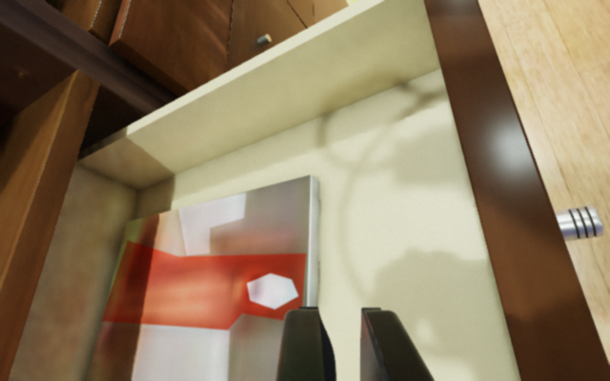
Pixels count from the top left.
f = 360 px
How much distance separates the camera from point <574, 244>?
Depth: 96.9 cm.
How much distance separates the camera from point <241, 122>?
Depth: 29.7 cm.
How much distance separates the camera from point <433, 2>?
Depth: 13.2 cm.
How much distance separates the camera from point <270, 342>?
Depth: 22.3 cm.
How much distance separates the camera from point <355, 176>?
Depth: 25.2 cm.
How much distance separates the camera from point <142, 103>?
Depth: 32.8 cm.
